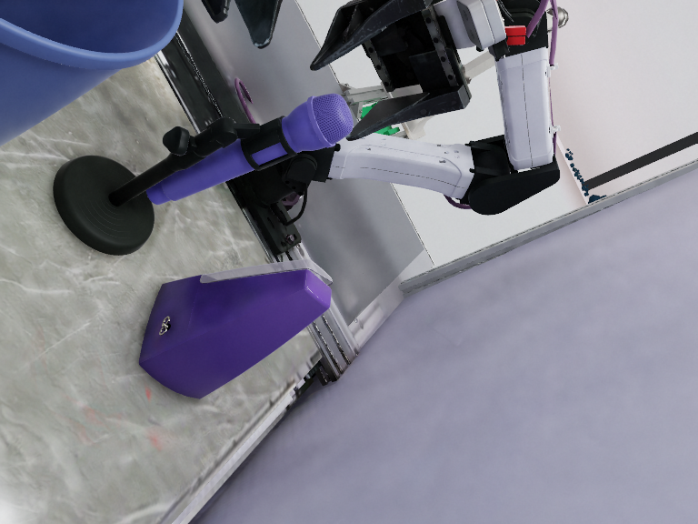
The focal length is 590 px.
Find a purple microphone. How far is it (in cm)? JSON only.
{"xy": [304, 131], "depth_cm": 54.0}
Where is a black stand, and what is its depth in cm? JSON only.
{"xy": [98, 198], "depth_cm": 60.5}
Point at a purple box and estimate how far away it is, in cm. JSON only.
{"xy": [222, 341], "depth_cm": 56.3}
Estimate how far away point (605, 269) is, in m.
0.688
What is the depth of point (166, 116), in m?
0.772
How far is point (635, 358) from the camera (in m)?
0.465
